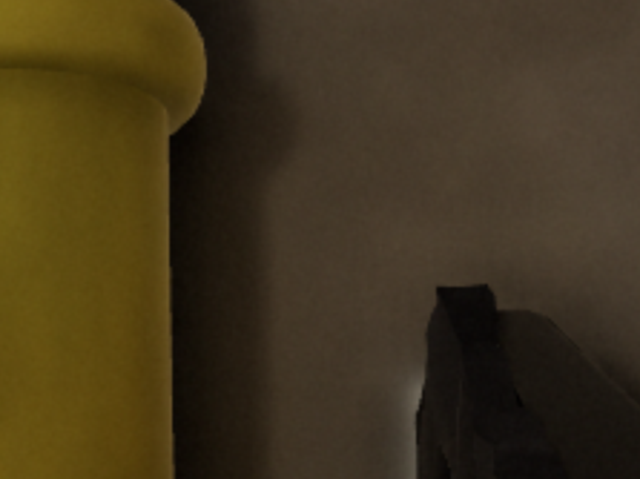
depth of the spot at pixel (x=35, y=67)
[1] 7.4 inches
[2] 32.5 inches
[3] 3.5 inches
[4] 15.5 inches
-> [3]
Depth ordering question: the spot at pixel (x=546, y=440) in front of the spot at pixel (x=437, y=10) relative to the camera?
[1] No
[2] Yes
-> [2]
how far away is the spot at pixel (x=394, y=104) from the camera in this shot
[1] 2.1 inches
[2] 4.0 inches
[3] 7.5 inches
-> [2]
How much is the distance from the spot at pixel (x=27, y=328) to the spot at pixel (x=546, y=440) in inches?
-> 1.0 inches.
How far are the spot at pixel (x=394, y=104) and the spot at pixel (x=457, y=187) from each other in inches?
-> 0.2 inches.
How far from the camera would you say the spot at pixel (x=457, y=187) is?
[1] 3.9 inches
[2] 2.8 inches
-> [1]
How far is the spot at pixel (x=35, y=245) from me, looking through this camera?
[1] 3.5 inches
[2] 2.2 inches
[3] 1.4 inches
[4] 0.8 inches
-> [1]
